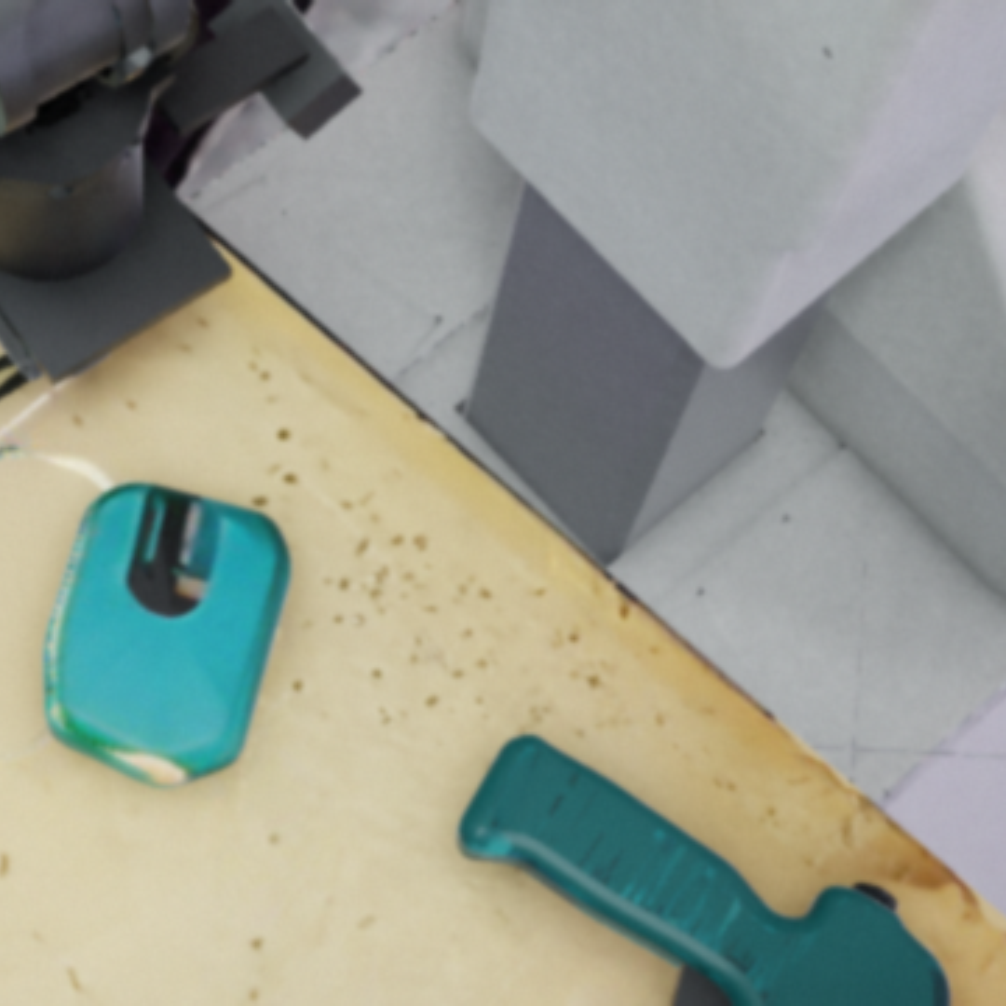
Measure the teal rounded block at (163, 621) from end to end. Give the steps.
Real size ≈ 9.5 cm
Opposite edges: (122, 773), (199, 495)
Size in the image = √((199 − 122)² + (773 − 495)²) = 288 px
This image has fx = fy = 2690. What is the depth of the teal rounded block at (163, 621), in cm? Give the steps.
Distance from the camera = focal length × real size / size in the image = 2690 × 9.5 / 288 = 88.7 cm
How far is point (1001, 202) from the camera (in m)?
1.30
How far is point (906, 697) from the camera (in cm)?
142.7
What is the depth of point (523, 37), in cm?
108.1
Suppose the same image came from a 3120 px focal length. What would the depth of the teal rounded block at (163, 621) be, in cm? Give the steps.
Distance from the camera = focal length × real size / size in the image = 3120 × 9.5 / 288 = 102.9 cm
